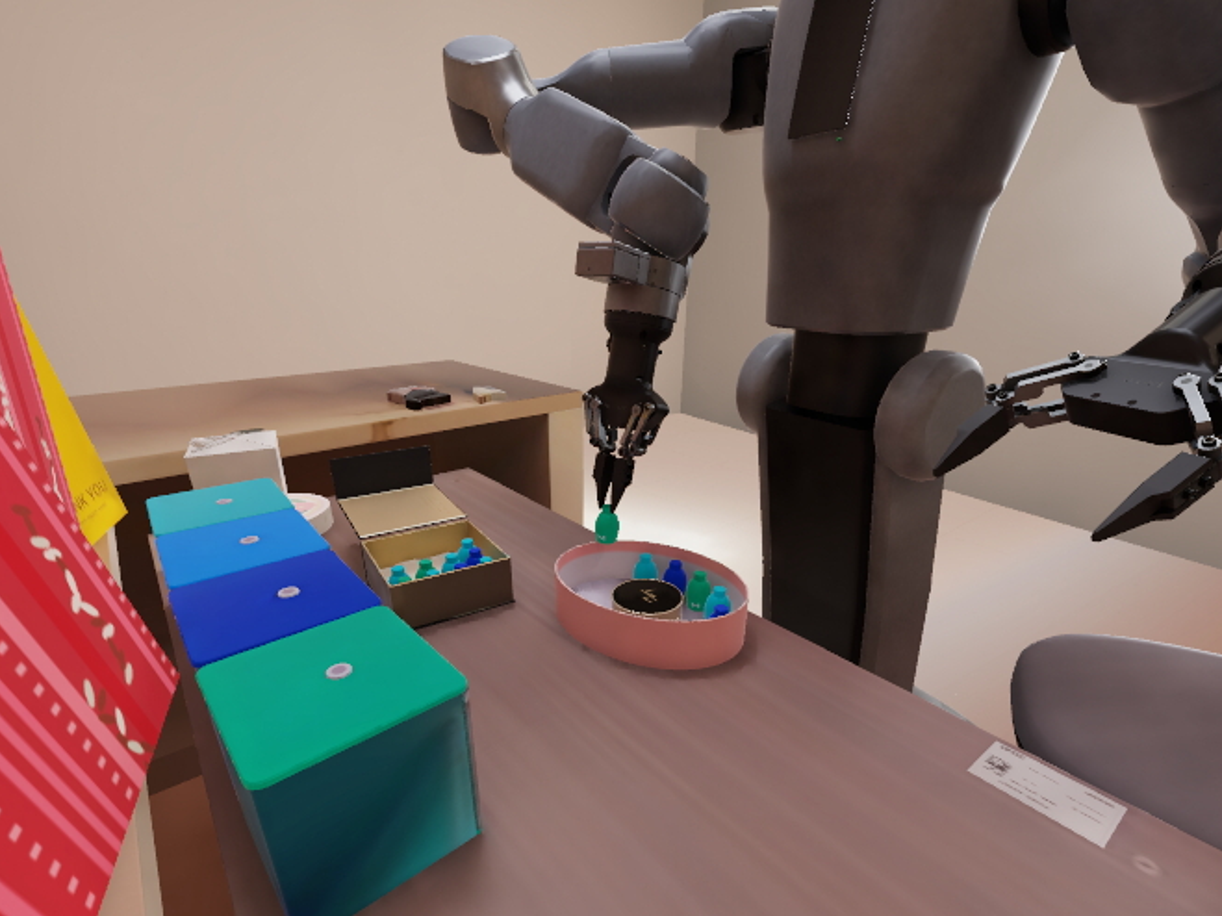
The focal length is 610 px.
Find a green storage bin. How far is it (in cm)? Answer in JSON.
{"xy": [301, 709], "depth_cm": 32.8}
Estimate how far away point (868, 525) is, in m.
0.747
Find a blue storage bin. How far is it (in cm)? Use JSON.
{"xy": [260, 599], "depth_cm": 43.6}
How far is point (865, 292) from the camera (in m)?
0.618
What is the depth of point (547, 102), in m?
0.647
